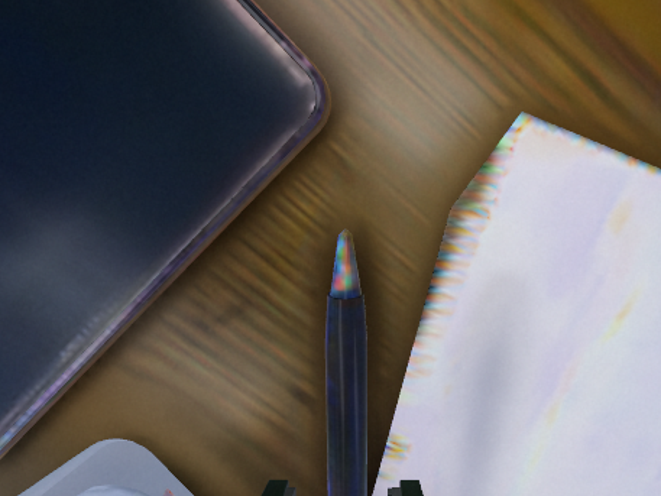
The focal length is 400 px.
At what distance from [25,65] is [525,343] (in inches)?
5.97

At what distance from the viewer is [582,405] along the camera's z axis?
11.7 centimetres

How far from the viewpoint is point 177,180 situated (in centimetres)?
10.6

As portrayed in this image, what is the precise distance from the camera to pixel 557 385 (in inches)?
4.57

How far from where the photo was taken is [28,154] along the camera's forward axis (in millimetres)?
109

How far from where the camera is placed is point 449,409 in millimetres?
122

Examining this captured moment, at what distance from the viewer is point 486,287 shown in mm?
112

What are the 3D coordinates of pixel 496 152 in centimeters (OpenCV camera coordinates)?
(4.7, -2.6, 10.3)

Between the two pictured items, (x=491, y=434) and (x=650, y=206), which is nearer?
(x=650, y=206)

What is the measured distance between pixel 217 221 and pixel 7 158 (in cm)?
5.5

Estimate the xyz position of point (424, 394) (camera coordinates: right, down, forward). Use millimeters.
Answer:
(30, 44, 122)

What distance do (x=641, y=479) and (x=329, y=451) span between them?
10.1 centimetres

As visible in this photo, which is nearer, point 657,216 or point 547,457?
point 657,216

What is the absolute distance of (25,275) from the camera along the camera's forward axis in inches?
4.61

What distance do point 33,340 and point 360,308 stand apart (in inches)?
3.55

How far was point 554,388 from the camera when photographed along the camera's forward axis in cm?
11.6

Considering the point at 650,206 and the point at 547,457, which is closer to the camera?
the point at 650,206
